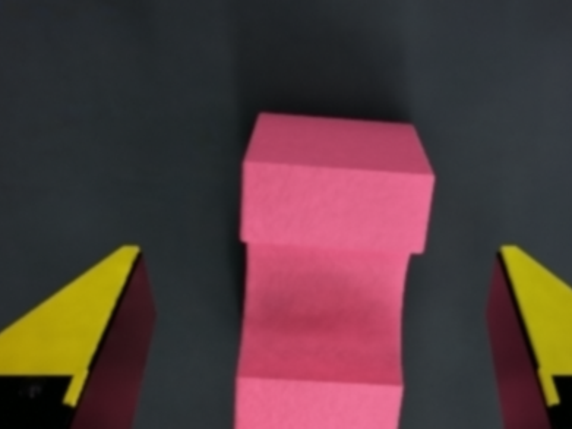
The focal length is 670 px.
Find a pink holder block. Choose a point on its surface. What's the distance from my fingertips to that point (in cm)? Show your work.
Where the fingertips would meet: pixel (320, 294), depth ≈ 13.3 cm
Pink holder block: pixel (331, 311), depth ≈ 17.9 cm
Ahead = object depth − fingertip depth = 17.9 − 13.3 = 4.6 cm
Right of the fingertips ≈ 0.1 cm
Down from the fingertips ≈ 1.1 cm
Straight-line distance = √(ahead² + right² + down²) = √(4.6² + 0.1² + 1.1²) = 4.7 cm
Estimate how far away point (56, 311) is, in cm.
11.1
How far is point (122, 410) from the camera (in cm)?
11.3
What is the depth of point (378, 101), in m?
0.18
